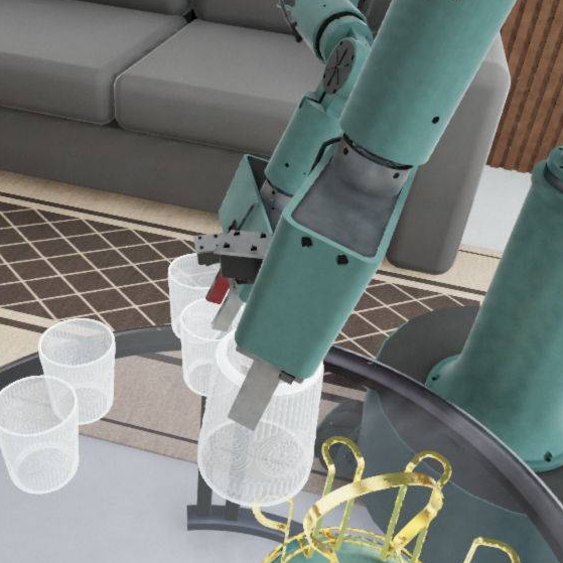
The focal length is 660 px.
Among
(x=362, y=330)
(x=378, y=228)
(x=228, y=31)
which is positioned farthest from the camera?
(x=228, y=31)

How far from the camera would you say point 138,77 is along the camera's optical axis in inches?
66.68

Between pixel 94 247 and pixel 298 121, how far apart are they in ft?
4.344

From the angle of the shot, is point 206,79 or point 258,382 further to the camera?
point 206,79

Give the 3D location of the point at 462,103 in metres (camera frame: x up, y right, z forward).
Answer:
(0.417, 0.423, 1.541)

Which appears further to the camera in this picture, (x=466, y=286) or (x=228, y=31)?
(x=228, y=31)

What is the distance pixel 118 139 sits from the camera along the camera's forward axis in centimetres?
180.8

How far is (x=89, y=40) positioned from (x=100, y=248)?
24.24 inches

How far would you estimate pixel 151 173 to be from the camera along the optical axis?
184.7 cm

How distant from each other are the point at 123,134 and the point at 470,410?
123.5cm

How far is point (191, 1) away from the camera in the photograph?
2214 millimetres

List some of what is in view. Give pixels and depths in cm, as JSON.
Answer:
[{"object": "clear glass tumbler", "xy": [40, 441], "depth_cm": 60.1}]

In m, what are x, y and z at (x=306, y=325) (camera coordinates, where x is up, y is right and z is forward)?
(-0.019, 0.011, 0.288)

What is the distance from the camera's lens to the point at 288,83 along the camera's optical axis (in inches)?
69.45

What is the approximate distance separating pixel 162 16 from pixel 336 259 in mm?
2134

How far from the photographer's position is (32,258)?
1712mm

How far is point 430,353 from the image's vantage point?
1168 millimetres

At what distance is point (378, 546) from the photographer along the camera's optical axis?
2.084 feet
